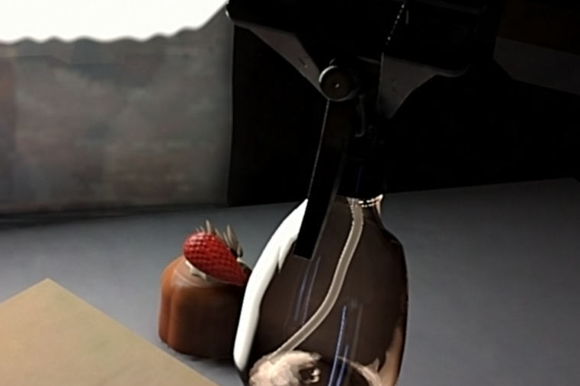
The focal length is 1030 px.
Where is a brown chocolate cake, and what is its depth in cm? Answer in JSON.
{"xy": [209, 328], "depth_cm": 57.0}
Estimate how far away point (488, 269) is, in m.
0.727
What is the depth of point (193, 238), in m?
0.567
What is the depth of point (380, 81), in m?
0.380
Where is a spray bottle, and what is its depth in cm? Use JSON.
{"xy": [340, 354], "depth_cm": 43.7}
